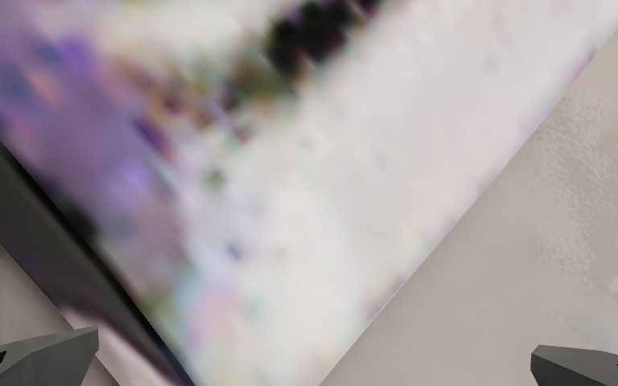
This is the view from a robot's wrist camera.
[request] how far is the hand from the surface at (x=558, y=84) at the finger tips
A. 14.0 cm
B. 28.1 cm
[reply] A.
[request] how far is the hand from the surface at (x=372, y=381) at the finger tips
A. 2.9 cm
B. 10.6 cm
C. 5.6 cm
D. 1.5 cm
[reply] B.
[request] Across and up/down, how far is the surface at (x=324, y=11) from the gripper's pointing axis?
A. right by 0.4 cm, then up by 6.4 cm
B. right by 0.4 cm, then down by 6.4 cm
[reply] A.
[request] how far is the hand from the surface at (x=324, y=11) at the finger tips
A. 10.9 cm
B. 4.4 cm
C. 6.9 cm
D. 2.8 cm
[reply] A.
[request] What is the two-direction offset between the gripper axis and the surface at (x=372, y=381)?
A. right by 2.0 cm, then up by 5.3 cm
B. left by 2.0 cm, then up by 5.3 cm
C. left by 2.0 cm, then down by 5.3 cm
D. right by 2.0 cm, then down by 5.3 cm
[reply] D.
